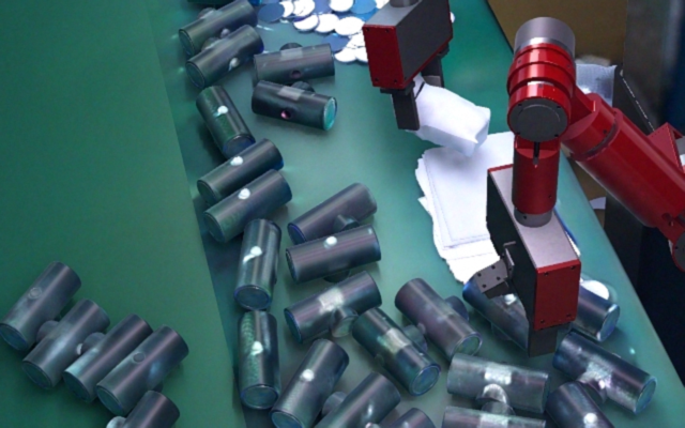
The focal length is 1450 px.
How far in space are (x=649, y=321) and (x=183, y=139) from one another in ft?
2.254

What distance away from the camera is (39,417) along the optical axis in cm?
168.4

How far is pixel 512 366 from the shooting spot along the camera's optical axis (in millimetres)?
1621

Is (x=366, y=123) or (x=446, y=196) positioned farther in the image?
(x=366, y=123)

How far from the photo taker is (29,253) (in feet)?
6.133

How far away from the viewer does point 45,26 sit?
86.50 inches

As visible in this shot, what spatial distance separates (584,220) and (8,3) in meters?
0.982

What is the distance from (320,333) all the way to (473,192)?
30.0 centimetres

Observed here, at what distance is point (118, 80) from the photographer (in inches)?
82.43

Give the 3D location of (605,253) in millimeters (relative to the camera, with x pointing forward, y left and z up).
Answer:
(1787, -324, -48)

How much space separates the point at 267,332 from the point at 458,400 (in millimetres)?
234

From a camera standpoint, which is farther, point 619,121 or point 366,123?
point 366,123

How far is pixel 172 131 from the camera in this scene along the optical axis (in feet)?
6.590

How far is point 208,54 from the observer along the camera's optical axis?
2043mm

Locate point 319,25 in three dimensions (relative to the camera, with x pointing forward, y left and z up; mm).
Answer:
(2135, 34, 278)

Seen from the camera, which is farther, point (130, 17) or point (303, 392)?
point (130, 17)

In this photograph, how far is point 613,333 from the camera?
1.699 m
